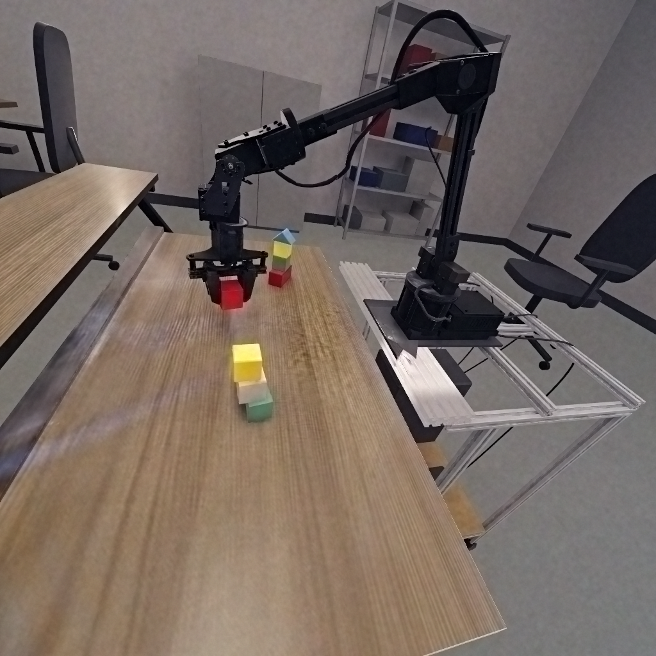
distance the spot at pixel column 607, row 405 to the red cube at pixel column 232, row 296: 67.6 cm
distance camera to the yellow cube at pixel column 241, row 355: 31.7 cm
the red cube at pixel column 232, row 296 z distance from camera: 40.6 cm
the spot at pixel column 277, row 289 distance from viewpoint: 62.1 cm
